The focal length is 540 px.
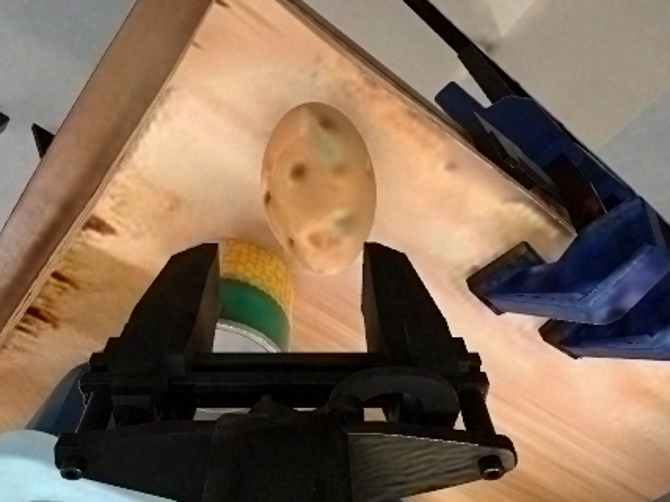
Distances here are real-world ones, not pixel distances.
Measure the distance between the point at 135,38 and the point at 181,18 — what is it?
0.020 metres

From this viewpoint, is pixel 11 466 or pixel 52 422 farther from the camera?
pixel 52 422

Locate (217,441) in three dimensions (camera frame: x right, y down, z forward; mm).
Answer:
(-24, 38, 114)

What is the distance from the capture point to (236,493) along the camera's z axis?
0.343ft

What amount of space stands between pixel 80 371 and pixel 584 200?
0.253 m

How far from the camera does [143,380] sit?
12.6cm

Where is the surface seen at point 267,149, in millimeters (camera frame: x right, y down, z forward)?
(-25, -37, 195)

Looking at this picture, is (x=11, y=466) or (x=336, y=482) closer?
(x=336, y=482)

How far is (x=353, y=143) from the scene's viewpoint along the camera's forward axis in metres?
0.186

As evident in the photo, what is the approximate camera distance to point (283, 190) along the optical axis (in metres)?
0.191

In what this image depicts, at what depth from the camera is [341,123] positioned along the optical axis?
18.5 cm

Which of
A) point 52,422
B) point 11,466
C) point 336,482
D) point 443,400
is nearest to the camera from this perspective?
point 336,482

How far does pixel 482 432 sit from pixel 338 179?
0.093m

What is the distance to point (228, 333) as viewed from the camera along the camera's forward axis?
211 millimetres

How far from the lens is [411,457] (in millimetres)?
124

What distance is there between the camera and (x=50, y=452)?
0.206 metres

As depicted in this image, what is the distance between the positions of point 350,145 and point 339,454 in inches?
4.16

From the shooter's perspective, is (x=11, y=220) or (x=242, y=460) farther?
(x=11, y=220)

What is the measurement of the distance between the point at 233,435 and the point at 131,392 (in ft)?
0.095

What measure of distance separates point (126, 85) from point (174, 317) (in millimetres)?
122

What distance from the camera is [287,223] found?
19.7 cm

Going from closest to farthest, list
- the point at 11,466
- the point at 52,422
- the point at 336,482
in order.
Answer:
1. the point at 336,482
2. the point at 11,466
3. the point at 52,422

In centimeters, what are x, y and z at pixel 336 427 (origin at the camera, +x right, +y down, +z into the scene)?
(0.0, 3.6, 11.7)
